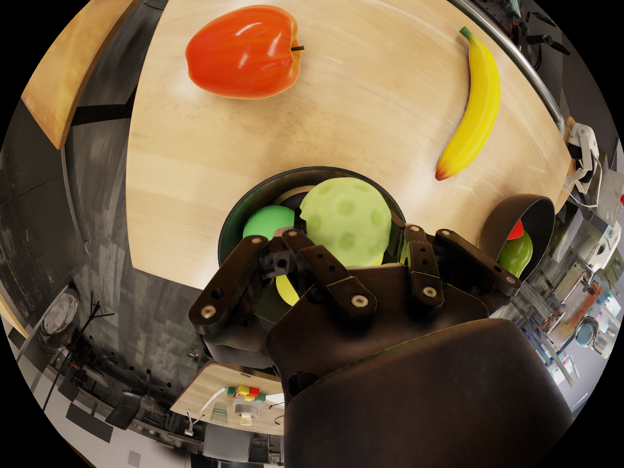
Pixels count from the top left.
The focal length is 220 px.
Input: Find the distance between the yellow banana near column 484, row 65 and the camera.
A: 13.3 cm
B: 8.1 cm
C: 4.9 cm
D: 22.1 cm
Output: A
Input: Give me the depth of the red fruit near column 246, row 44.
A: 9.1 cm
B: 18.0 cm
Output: A
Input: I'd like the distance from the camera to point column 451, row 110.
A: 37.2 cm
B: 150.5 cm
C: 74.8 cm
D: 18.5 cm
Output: D
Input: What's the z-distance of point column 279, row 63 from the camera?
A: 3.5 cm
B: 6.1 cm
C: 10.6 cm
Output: C
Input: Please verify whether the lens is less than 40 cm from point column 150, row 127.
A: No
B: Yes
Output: B
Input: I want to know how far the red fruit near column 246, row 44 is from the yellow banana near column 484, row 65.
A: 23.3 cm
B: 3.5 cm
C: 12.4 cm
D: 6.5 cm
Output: A
